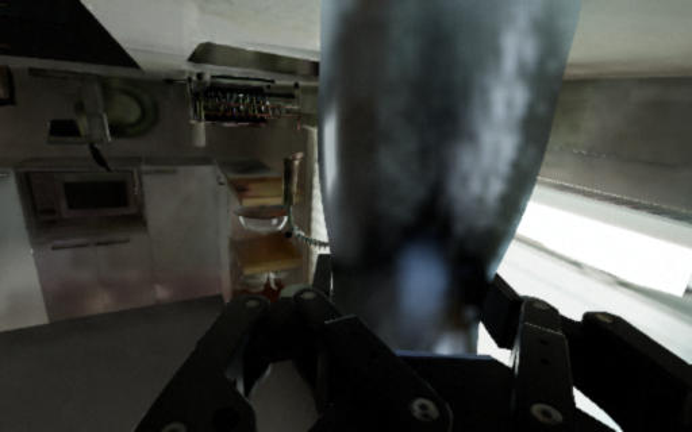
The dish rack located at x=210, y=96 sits 1368 mm from the camera.
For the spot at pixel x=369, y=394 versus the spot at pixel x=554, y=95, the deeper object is the spot at pixel x=554, y=95.
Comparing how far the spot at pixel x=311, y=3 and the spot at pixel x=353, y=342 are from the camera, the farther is the spot at pixel x=311, y=3.
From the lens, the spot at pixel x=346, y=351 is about 86 mm away.
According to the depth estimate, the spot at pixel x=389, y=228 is 106 mm from the camera.
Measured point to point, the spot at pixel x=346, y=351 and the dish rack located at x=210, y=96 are 1487 mm apart.
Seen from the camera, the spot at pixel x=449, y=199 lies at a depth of 97 mm.
